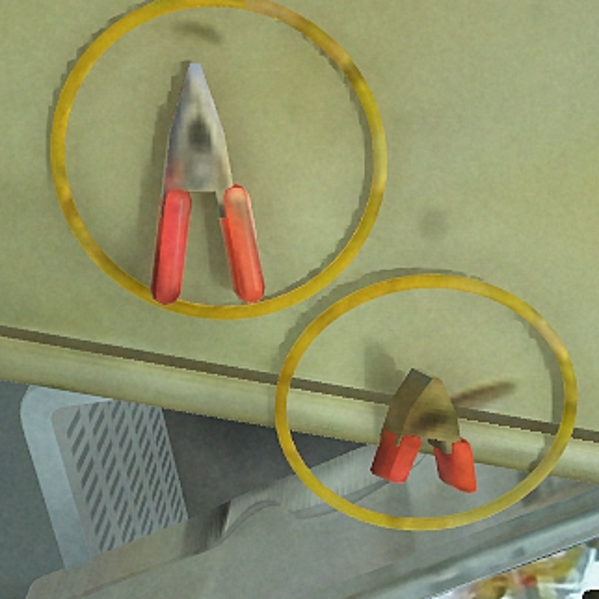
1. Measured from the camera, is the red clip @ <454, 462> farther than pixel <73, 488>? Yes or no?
no
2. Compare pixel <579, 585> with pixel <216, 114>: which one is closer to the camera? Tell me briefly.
I'd say pixel <216, 114>.
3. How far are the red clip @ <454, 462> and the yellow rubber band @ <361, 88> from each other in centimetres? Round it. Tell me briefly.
6 centimetres or so.
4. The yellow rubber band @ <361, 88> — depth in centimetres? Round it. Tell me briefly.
Maybe 14 centimetres.
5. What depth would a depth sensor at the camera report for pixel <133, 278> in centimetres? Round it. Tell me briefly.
Pixel <133, 278> sits about 15 centimetres away.
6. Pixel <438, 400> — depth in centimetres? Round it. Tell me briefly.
15 centimetres.
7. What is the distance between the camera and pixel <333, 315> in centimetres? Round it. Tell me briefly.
15 centimetres, roughly.
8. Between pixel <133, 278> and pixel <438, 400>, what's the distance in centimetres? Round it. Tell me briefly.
About 5 centimetres apart.
